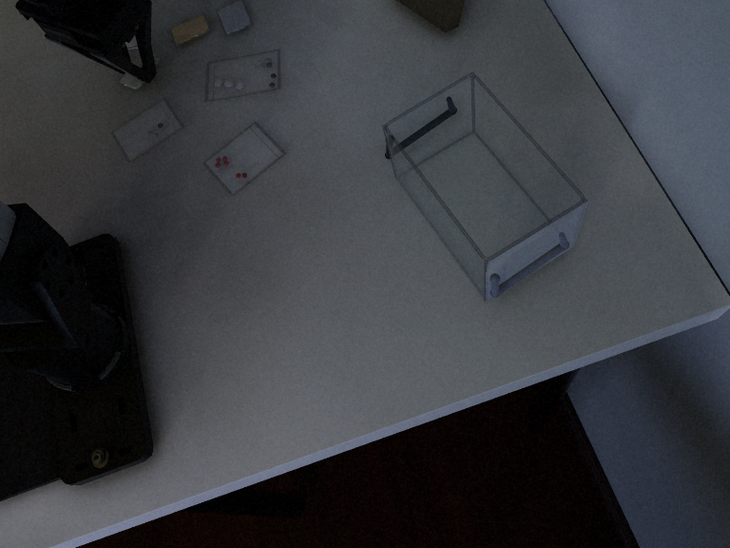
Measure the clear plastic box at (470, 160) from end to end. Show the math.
True span: about 15.1 cm
Edges: (426, 99), (546, 264)
Span in the image = sqrt((546 - 426)^2 + (264 - 99)^2) = 204 px
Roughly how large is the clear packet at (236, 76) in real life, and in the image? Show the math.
True span: about 7.5 cm
Edges: (205, 82), (280, 69)
Span in the image = sqrt((280 - 205)^2 + (82 - 69)^2) = 76 px
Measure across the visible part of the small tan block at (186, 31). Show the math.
True span: about 4.0 cm
Edges: (172, 38), (208, 22)
Span in the image = sqrt((208 - 172)^2 + (38 - 22)^2) = 39 px
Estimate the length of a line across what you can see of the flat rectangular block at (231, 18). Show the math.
True span: about 3.0 cm
Edges: (220, 23), (247, 12)
Span in the image = sqrt((247 - 220)^2 + (23 - 12)^2) = 29 px
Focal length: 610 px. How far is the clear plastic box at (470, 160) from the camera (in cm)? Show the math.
Depth = focal length * true span / span in the image = 610 * 15.1 / 204 = 45.2 cm
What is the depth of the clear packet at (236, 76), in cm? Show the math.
Depth = focal length * true span / span in the image = 610 * 7.5 / 76 = 60.2 cm
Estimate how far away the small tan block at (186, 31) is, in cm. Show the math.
Depth = focal length * true span / span in the image = 610 * 4.0 / 39 = 62.6 cm
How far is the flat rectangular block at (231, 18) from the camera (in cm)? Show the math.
Depth = focal length * true span / span in the image = 610 * 3.0 / 29 = 63.1 cm
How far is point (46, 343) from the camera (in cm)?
41.6
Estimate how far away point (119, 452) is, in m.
0.455
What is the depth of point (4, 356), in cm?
51.2
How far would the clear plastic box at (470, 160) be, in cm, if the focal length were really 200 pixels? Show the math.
Depth = focal length * true span / span in the image = 200 * 15.1 / 204 = 14.8 cm
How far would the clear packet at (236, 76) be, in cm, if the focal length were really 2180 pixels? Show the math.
Depth = focal length * true span / span in the image = 2180 * 7.5 / 76 = 215.1 cm
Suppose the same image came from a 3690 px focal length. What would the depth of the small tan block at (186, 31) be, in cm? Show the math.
Depth = focal length * true span / span in the image = 3690 * 4.0 / 39 = 378.5 cm
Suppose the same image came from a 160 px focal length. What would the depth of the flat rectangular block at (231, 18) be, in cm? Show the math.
Depth = focal length * true span / span in the image = 160 * 3.0 / 29 = 16.6 cm
